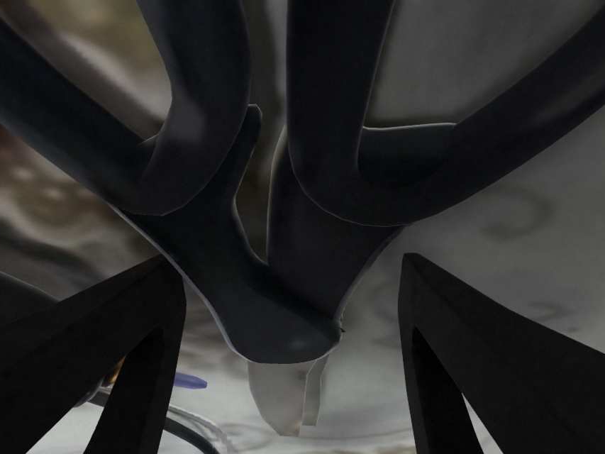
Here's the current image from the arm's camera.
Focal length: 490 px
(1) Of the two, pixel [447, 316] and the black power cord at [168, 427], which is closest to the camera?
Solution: Pixel [447, 316]
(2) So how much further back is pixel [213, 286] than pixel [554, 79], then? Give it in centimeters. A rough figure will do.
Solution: Roughly 3cm
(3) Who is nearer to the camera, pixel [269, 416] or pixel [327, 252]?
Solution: Pixel [327, 252]
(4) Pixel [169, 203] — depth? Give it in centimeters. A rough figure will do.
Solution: Roughly 7cm
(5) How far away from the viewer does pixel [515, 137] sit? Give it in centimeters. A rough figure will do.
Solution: Roughly 6cm
